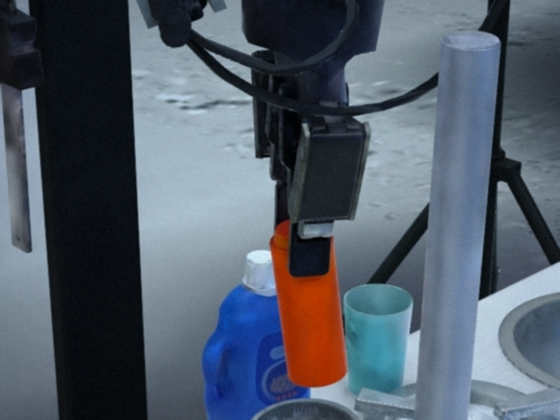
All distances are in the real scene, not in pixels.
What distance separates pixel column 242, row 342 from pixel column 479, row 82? About 0.4 m.
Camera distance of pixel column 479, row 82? About 0.7 m.
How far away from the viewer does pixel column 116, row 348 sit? About 1.3 m.
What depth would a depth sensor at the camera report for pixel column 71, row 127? About 1.2 m.
